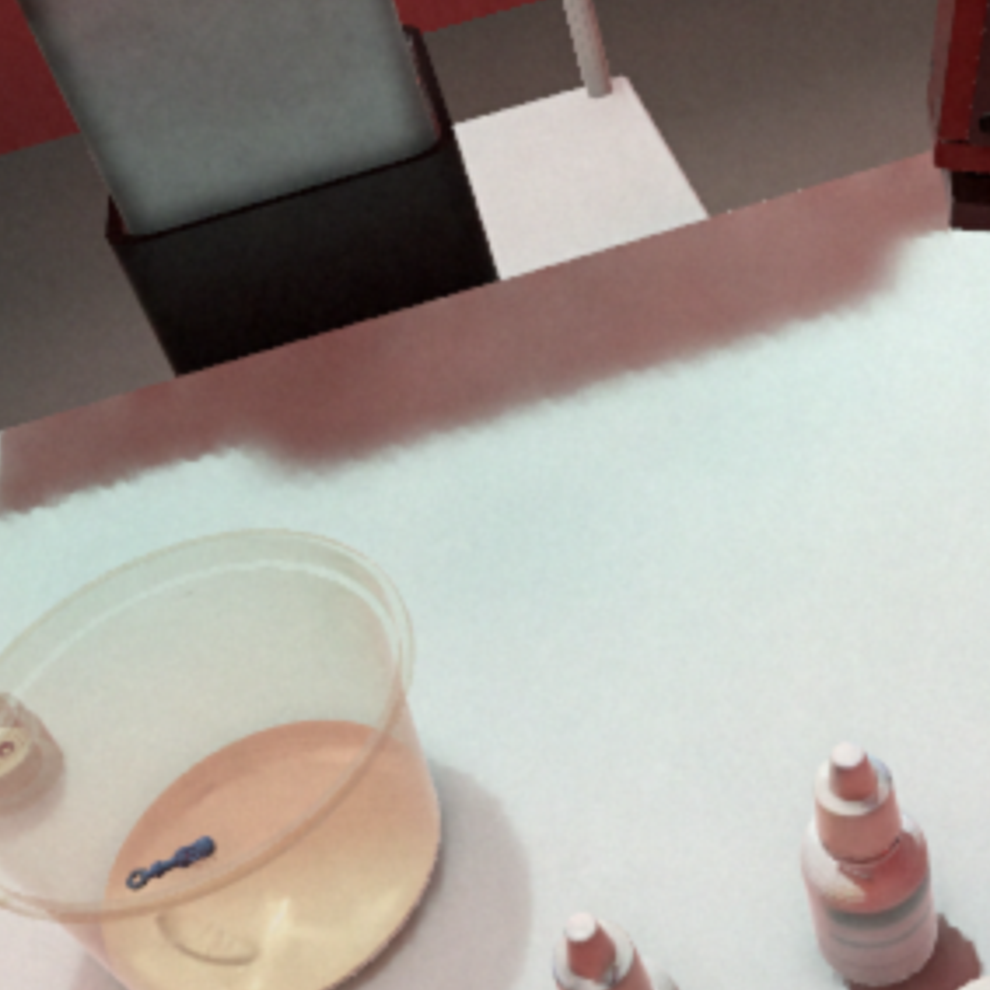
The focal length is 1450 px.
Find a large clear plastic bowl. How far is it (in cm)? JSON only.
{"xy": [57, 771], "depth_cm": 40.2}
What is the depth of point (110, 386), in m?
2.025
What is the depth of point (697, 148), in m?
2.226
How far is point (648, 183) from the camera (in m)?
1.259
